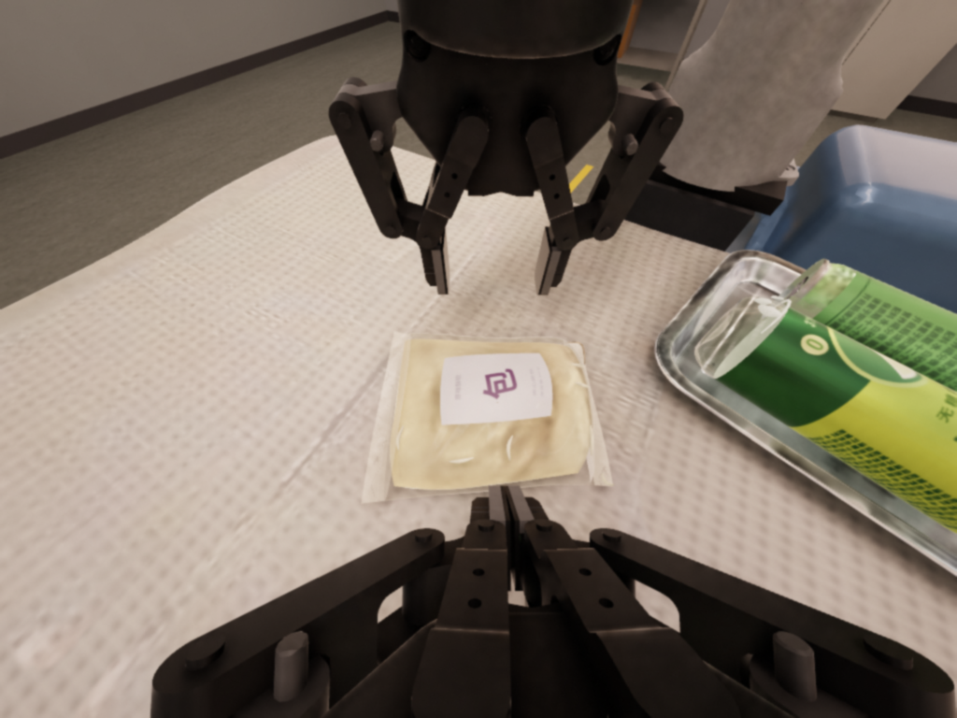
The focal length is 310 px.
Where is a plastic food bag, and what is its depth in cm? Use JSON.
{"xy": [474, 413], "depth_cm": 16.6}
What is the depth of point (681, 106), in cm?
33.7
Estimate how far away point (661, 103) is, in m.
0.119
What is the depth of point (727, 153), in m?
0.324
